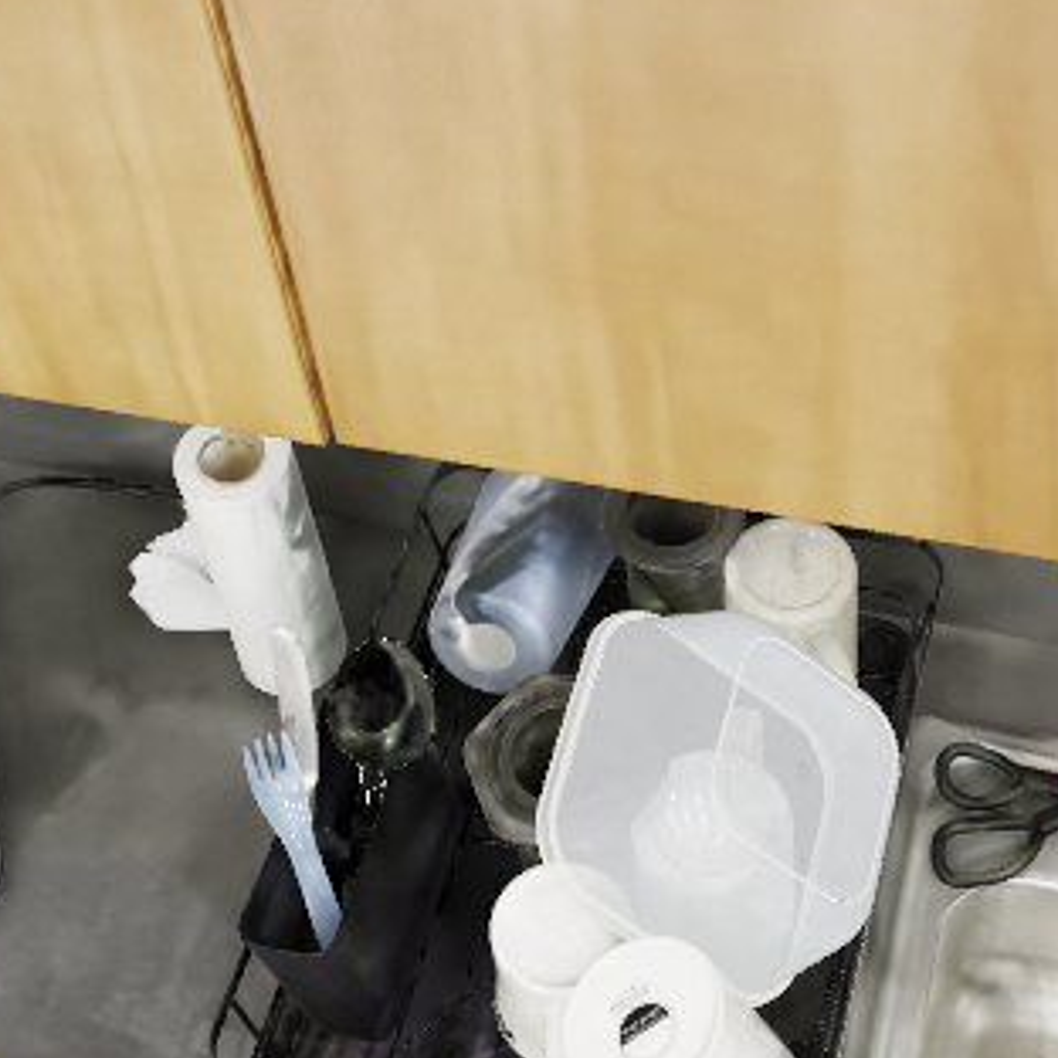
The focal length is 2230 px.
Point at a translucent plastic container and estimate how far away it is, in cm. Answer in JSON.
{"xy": [747, 859], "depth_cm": 106.6}
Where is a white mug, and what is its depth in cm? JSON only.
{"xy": [639, 1046], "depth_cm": 105.5}
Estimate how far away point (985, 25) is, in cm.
61.0
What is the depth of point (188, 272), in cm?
79.4
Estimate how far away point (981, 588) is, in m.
1.329
